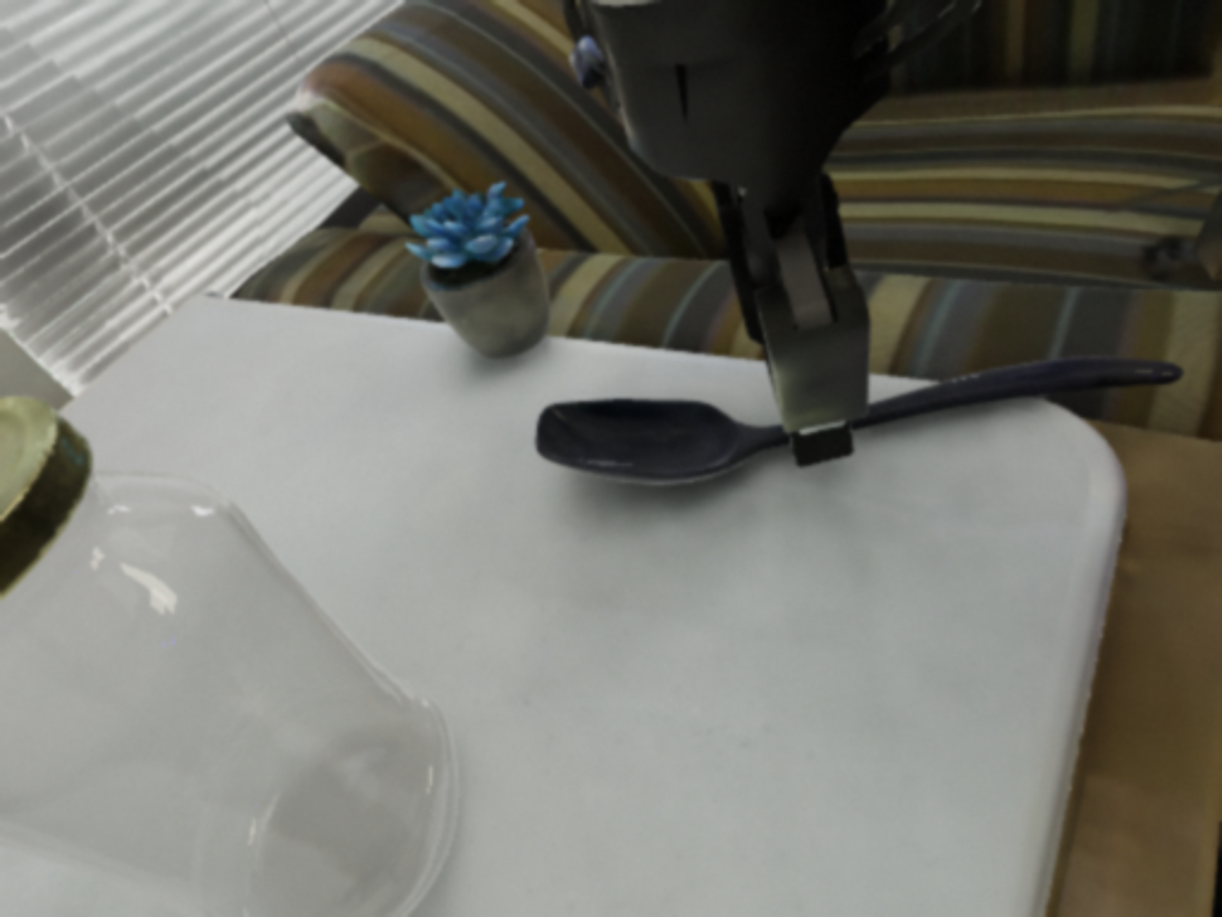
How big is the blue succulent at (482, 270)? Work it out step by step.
Physical size ~ 8.5 cm
Opposite edges: (453, 193), (514, 355)
Size in the image = sqrt((514 - 453)**2 + (355 - 193)**2) = 173 px
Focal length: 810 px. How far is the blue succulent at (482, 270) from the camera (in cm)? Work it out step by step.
Depth = focal length * physical size / size in the image = 810 * 8.5 / 173 = 39.8 cm
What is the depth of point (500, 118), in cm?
67.6
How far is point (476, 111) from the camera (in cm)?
66.8
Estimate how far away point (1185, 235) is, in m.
0.695
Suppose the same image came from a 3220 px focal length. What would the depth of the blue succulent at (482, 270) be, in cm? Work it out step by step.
Depth = focal length * physical size / size in the image = 3220 * 8.5 / 173 = 158.2 cm
